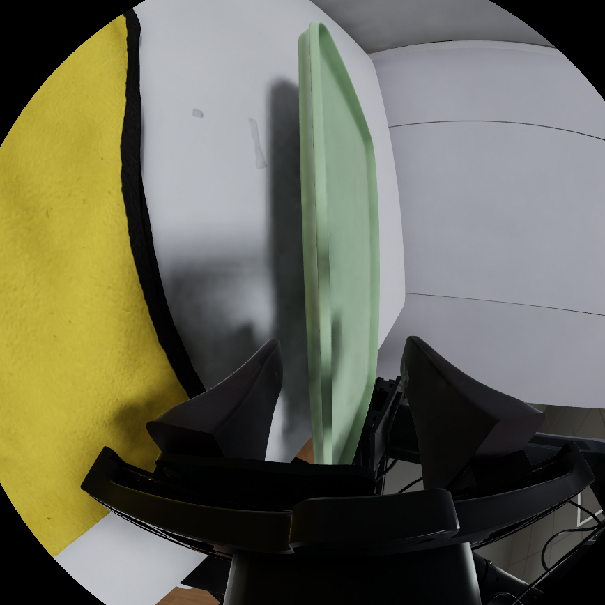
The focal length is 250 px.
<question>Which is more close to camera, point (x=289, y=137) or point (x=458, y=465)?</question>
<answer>Point (x=458, y=465)</answer>
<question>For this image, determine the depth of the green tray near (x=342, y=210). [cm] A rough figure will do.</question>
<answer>About 18 cm</answer>
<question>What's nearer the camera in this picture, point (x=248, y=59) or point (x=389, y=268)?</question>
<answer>Point (x=248, y=59)</answer>
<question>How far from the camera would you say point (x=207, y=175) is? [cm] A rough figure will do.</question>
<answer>About 13 cm</answer>
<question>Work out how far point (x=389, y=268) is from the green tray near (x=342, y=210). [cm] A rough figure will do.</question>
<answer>About 28 cm</answer>
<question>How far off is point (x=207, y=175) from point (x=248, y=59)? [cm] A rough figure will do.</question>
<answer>About 12 cm</answer>
